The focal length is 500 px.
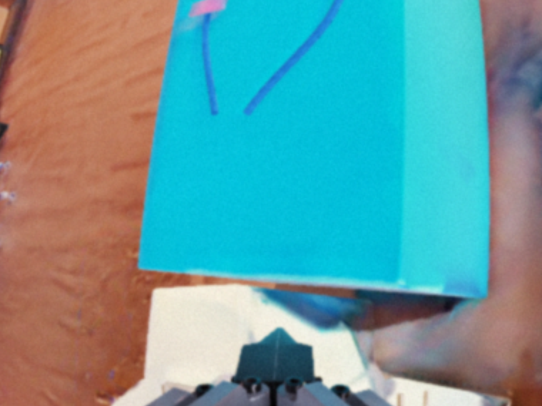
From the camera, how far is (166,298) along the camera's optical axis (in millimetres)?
345

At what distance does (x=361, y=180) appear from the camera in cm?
25.4

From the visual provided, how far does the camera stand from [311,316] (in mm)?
344

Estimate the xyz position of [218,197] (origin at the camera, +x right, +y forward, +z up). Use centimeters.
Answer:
(-3.4, 32.1, 0.4)

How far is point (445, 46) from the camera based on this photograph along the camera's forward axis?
1.018 feet

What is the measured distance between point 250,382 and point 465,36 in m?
0.326

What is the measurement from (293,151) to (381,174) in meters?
0.062

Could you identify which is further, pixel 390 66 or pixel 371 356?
pixel 371 356

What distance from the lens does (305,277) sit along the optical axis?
26.3 cm

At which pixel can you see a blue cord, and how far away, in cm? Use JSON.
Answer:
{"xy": [211, 4], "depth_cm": 36.8}

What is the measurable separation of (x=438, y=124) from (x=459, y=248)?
81mm

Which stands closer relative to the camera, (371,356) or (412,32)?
(412,32)

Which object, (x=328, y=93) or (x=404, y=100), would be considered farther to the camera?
(x=328, y=93)

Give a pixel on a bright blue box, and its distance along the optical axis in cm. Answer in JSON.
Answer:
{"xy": [307, 177], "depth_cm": 27.7}

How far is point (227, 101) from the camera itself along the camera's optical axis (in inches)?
13.26

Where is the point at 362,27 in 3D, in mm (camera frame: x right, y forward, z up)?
(52, 276, 104)

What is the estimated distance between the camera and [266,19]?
33.2 cm

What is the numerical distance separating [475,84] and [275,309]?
0.757ft

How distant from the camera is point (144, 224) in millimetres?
369
